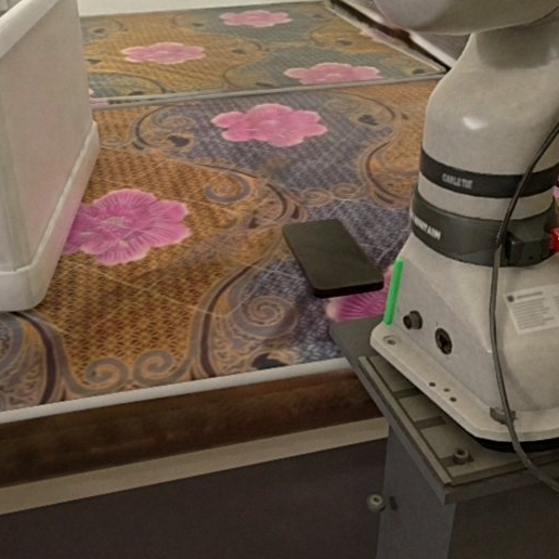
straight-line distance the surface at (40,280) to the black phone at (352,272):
0.351 meters
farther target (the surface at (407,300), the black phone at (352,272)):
the black phone at (352,272)
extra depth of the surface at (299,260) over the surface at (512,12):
0.383 meters
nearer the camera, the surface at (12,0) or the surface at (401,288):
the surface at (401,288)
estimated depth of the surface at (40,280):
0.802 meters
